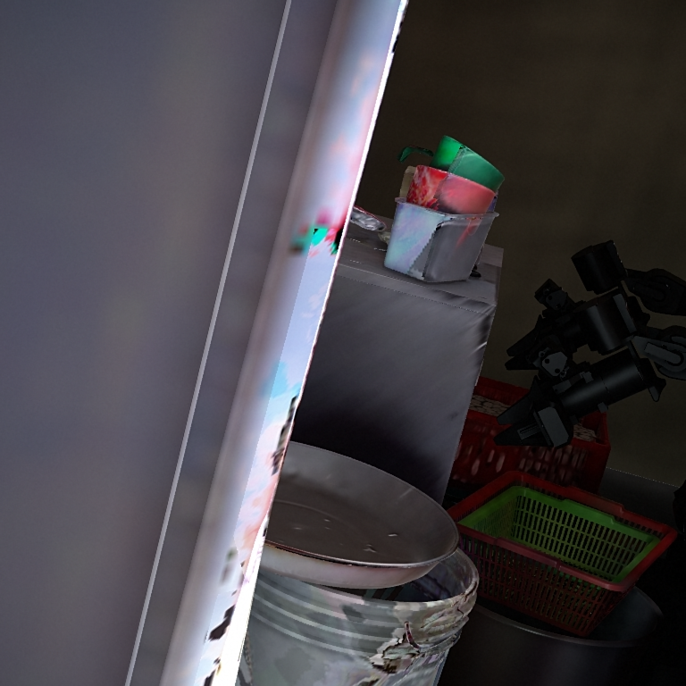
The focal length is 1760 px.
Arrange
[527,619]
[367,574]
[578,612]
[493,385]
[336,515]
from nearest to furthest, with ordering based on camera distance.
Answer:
[367,574]
[336,515]
[578,612]
[527,619]
[493,385]

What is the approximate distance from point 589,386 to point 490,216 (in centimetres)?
25.2

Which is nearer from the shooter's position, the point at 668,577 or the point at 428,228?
the point at 428,228

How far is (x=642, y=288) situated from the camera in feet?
8.585

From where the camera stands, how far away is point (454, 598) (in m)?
2.012

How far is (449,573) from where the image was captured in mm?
2174

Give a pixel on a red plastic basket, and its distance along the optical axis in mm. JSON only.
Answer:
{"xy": [614, 598], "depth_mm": 2356}

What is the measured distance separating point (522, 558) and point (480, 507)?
0.565 feet

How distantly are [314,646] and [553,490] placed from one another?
746mm

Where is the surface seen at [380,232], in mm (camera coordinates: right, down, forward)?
(51, -151, 2406)

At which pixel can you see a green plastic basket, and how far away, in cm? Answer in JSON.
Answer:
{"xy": [495, 510], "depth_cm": 252.4}

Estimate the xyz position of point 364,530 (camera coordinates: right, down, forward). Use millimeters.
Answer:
(27, 228, 2141)

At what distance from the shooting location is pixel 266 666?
78.96 inches

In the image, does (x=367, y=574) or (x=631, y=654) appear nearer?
(x=367, y=574)

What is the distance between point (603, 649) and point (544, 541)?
11.41 inches

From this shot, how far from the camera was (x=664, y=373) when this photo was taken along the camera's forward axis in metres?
2.213

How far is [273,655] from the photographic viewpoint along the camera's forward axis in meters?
1.998

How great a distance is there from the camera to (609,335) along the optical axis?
7.278 feet

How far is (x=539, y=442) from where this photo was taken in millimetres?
2224

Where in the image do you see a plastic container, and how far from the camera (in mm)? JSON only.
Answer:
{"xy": [414, 226], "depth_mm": 2230}
